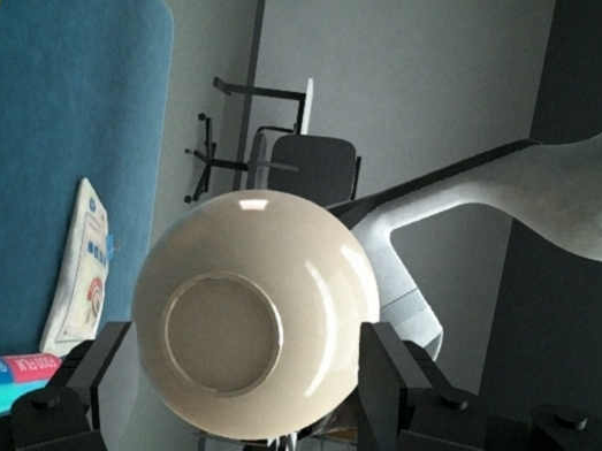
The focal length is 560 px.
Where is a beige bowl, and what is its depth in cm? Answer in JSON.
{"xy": [280, 307], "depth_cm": 21.4}
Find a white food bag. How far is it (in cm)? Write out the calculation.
Location: (90, 253)
Opposite edges: (64, 355), (101, 204)
Span in pixels = √((101 − 64)² + (355 − 204)²) = 155 px
True span ≈ 18.6 cm
Depth = focal length × true span / span in pixels = 560 × 18.6 / 155 = 67.2 cm
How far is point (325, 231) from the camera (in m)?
0.242
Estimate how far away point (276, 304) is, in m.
0.214
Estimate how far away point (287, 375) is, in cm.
21.5
